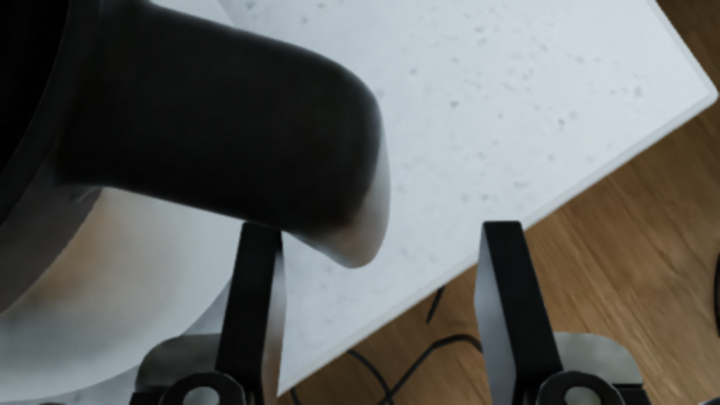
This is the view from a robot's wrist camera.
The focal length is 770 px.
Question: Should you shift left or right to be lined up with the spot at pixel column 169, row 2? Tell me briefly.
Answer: Going by the photo, left.

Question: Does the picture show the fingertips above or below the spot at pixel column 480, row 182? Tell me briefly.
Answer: In the picture, the fingertips are below the spot at pixel column 480, row 182.

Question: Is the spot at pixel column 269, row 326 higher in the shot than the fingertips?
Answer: No.

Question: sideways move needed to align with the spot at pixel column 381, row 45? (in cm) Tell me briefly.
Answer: Around 0.4 cm right.

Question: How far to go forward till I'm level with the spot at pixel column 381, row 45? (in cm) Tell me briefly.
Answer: Looks like 15.0 cm.

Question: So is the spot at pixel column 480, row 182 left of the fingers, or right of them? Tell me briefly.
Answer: Going by the photo, right.

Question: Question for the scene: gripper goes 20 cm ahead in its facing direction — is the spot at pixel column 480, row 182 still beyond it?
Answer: No

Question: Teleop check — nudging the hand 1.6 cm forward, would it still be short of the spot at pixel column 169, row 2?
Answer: Yes

